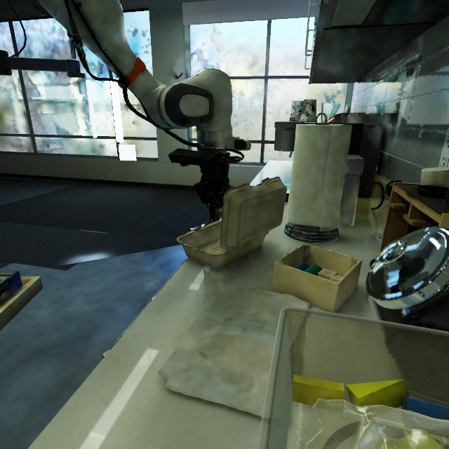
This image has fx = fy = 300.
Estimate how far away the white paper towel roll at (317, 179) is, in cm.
80.4
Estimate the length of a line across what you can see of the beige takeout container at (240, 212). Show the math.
Actual span ≈ 28.1 cm
Opposite edges: (198, 261), (281, 181)
Apparent span = √((281 - 198)² + (261 - 181)²) = 115 px
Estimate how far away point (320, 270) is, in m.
0.635
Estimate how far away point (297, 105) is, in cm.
124.2
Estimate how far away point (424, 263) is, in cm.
35.7
